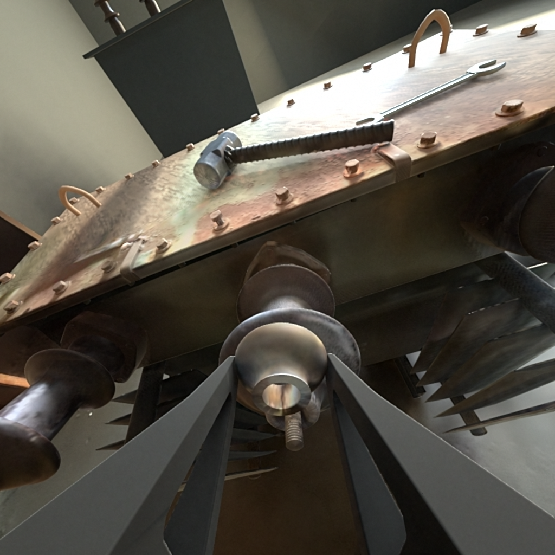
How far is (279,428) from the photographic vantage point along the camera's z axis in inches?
6.74

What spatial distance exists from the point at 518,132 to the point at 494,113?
37 mm

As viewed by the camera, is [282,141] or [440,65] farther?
[440,65]

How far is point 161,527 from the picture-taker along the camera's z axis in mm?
42

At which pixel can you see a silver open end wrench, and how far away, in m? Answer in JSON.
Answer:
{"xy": [476, 72], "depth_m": 0.316}

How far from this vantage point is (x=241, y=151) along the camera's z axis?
1.168 ft

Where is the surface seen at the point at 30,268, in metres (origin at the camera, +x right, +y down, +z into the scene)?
(-0.484, -0.018, 0.428)

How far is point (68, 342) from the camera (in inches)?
15.53

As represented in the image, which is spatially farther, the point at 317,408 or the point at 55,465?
the point at 55,465

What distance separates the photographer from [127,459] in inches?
1.78

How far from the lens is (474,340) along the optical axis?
1.679ft

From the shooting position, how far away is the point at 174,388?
57.0cm

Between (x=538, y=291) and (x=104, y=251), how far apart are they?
0.748m

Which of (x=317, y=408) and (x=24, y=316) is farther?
(x=24, y=316)

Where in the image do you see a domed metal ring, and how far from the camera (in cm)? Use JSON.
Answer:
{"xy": [279, 348], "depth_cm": 8.7}

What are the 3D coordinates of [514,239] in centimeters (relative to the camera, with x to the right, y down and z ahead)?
(34.8, -5.6, 32.0)

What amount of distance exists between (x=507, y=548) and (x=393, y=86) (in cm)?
56.6

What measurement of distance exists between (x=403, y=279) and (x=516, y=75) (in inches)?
12.19

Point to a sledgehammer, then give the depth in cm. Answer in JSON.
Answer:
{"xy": [215, 169], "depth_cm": 34.5}

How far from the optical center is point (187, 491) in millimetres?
71

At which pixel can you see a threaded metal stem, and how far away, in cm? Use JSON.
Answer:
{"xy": [294, 437], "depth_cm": 14.6}
